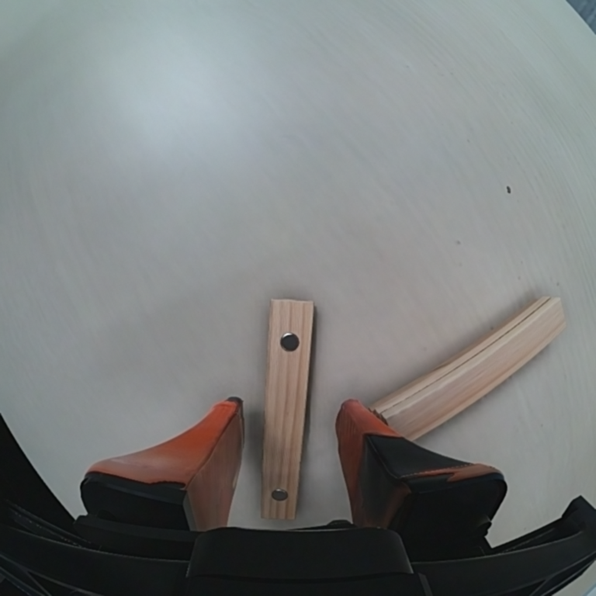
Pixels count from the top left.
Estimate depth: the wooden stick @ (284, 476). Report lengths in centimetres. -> 11.9 centimetres
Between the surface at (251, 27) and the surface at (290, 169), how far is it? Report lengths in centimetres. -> 9.7 centimetres
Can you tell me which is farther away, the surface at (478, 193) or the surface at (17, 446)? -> the surface at (17, 446)
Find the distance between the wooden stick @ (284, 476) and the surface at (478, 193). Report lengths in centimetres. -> 16.3 centimetres
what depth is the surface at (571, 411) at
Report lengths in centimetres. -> 13.3 centimetres
